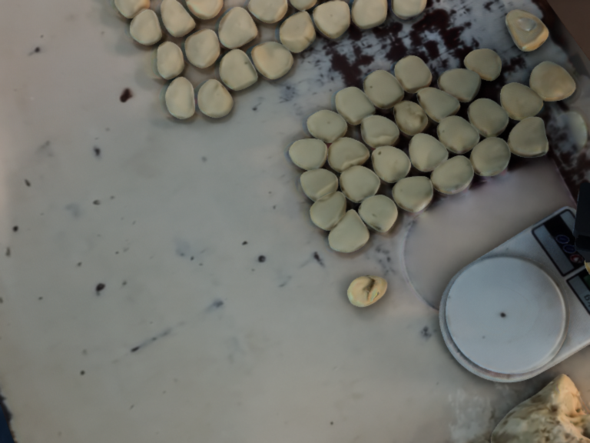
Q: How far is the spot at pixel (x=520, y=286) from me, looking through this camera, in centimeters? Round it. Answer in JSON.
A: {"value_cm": 109}
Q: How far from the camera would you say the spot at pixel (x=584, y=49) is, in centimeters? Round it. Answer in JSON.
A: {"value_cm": 215}
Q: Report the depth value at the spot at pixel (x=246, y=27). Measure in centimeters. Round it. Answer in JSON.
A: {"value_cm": 128}
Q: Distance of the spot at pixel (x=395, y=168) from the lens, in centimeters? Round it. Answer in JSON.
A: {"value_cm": 117}
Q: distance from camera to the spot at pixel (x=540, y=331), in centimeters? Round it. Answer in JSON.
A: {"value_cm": 107}
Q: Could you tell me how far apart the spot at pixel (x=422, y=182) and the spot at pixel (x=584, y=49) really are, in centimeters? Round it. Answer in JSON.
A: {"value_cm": 117}
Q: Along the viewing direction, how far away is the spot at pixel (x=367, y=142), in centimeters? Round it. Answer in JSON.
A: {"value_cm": 120}
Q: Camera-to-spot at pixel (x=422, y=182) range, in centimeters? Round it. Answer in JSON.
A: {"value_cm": 116}
